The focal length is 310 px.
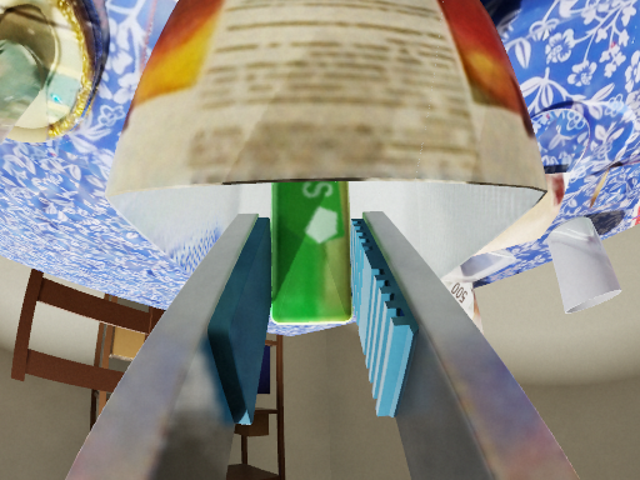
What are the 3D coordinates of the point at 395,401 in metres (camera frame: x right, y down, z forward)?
(0.012, 0.025, 0.042)

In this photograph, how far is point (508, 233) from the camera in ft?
0.647

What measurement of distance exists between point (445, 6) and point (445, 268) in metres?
0.071

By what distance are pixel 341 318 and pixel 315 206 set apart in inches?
1.19

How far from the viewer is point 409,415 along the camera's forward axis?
39 mm

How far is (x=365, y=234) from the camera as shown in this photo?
0.069 m

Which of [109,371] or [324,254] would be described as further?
[109,371]

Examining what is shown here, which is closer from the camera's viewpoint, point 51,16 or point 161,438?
point 161,438

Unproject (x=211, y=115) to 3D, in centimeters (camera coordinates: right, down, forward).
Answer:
(-1.6, -1.9, 4.2)

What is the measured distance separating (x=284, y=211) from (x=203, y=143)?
0.042 m

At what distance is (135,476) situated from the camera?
16 mm

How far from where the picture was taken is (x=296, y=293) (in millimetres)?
79

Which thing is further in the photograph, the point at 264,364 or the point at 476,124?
the point at 264,364

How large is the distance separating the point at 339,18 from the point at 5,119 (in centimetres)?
14.8

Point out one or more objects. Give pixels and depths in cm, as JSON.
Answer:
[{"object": "grey cup", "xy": [571, 259], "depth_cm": 24.4}]

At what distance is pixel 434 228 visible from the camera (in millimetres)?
97

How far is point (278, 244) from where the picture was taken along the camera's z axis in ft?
0.264

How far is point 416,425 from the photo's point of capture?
0.035 metres
